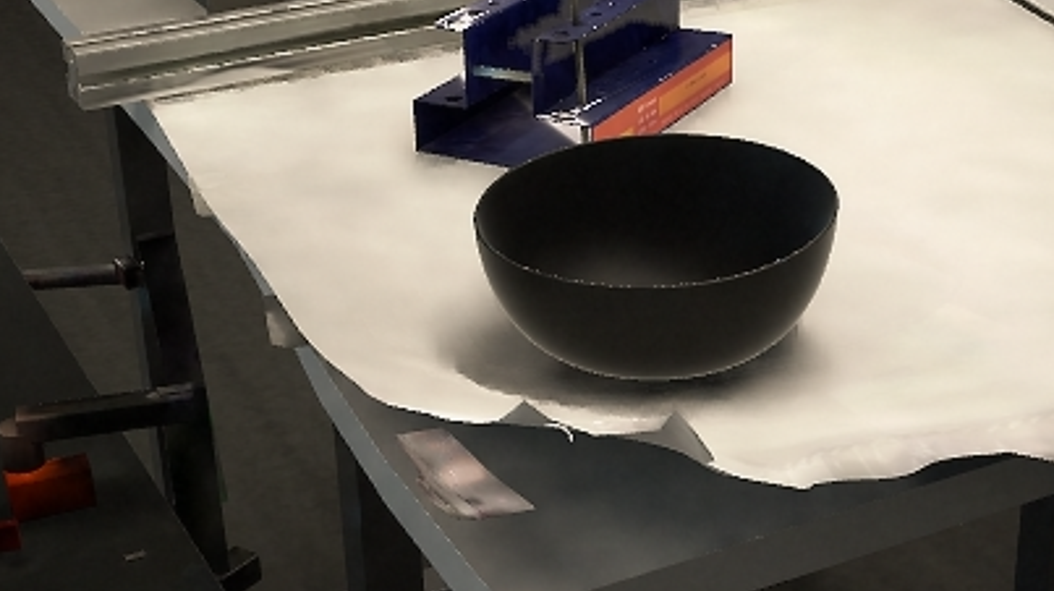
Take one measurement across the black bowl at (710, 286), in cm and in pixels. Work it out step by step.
Real span ≈ 15.6 cm
Edge pixels: (481, 256), (829, 256)
Span in pixels = 829 - 481 = 348 px
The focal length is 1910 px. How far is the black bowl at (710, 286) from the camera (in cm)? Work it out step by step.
Depth = focal length × real span / span in pixels = 1910 × 15.6 / 348 = 85.6 cm
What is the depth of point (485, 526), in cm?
77.0
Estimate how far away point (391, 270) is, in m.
0.987
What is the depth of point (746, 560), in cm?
75.7
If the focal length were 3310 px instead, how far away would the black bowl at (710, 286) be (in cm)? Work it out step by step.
Depth = focal length × real span / span in pixels = 3310 × 15.6 / 348 = 148.4 cm
